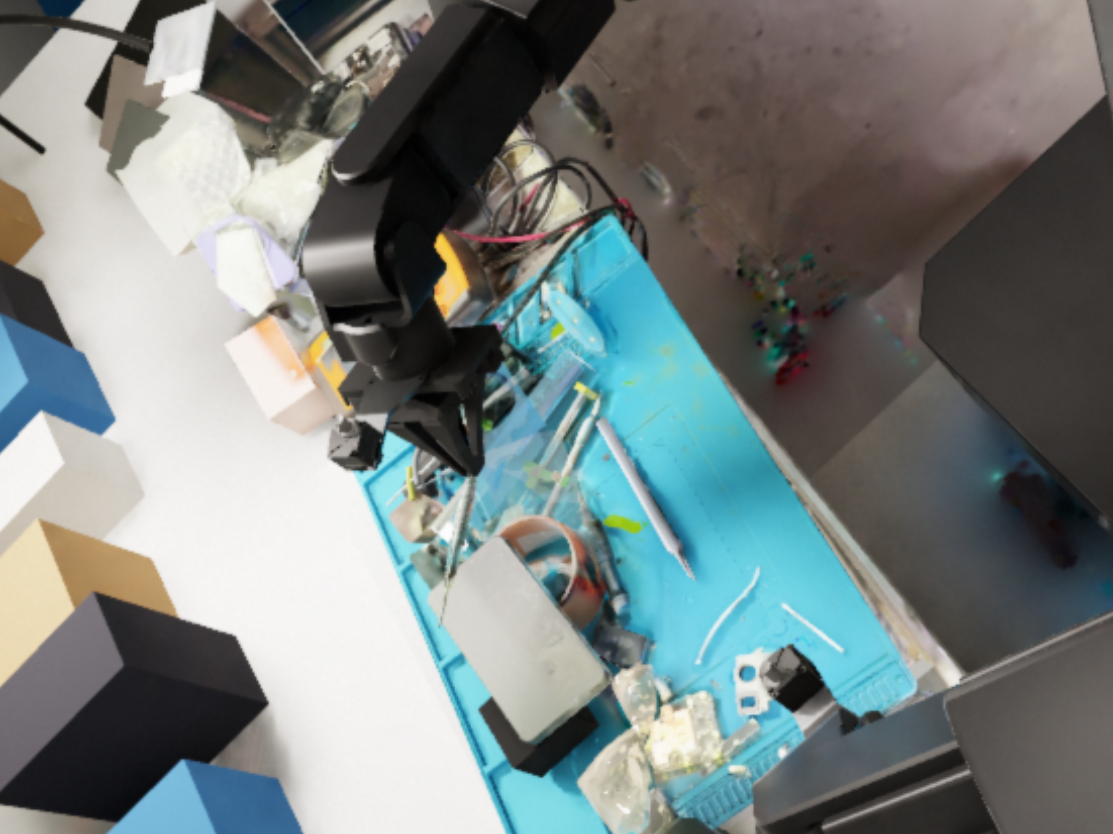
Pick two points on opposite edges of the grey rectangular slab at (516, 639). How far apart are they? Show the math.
Physical size ≈ 7.9 cm
Opposite edges: (475, 671), (560, 605)
Size in the image = sqrt((560 - 475)^2 + (671 - 605)^2) = 108 px
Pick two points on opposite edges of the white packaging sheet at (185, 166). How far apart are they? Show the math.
Physical size ≈ 12.5 cm
Opposite edges: (143, 214), (231, 117)
Size in the image = sqrt((231 - 143)^2 + (214 - 117)^2) = 131 px
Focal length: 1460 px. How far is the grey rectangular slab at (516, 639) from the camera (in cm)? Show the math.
Depth = focal length * physical size / size in the image = 1460 * 7.9 / 108 = 106.8 cm
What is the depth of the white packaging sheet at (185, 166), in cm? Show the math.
Depth = focal length * physical size / size in the image = 1460 * 12.5 / 131 = 139.3 cm
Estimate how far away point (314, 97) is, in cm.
135.1
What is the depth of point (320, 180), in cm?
131.1
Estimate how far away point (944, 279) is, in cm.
161.2
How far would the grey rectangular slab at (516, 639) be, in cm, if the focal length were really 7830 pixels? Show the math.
Depth = focal length * physical size / size in the image = 7830 * 7.9 / 108 = 572.8 cm
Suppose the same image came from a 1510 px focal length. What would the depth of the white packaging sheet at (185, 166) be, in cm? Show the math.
Depth = focal length * physical size / size in the image = 1510 * 12.5 / 131 = 144.1 cm
